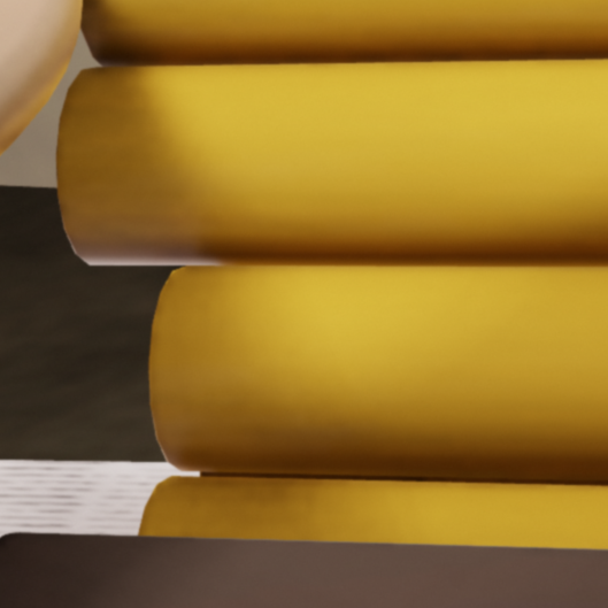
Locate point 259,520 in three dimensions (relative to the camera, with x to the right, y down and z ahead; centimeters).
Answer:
(-0.7, 3.6, 50.1)

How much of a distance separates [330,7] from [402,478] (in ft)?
0.27

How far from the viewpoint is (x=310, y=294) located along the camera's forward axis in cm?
50.7

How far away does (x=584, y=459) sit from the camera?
0.50 metres

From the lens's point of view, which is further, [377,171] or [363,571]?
[377,171]

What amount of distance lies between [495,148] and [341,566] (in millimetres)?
108

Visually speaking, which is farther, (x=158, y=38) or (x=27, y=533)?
(x=158, y=38)

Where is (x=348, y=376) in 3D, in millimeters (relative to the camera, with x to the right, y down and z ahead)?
(7, 12, 500)

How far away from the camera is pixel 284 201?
1.696ft

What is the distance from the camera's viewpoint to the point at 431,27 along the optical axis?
20.52 inches

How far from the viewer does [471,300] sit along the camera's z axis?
0.50 metres

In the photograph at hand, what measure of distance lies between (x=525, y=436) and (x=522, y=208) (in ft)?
0.13

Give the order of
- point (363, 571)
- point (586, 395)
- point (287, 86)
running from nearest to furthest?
point (363, 571)
point (586, 395)
point (287, 86)

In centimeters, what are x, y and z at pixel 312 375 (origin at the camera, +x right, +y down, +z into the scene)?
(0.1, 1.2, 50.2)

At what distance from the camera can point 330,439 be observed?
0.51 metres

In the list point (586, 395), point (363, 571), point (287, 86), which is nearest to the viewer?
point (363, 571)

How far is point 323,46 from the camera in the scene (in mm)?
530

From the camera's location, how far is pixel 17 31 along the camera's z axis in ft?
1.49

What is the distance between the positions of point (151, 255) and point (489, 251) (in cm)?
6.2

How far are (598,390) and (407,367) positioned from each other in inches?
1.26

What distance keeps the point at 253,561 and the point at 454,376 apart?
8.0 cm

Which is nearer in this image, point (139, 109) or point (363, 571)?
point (363, 571)

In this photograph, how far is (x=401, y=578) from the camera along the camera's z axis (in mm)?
415
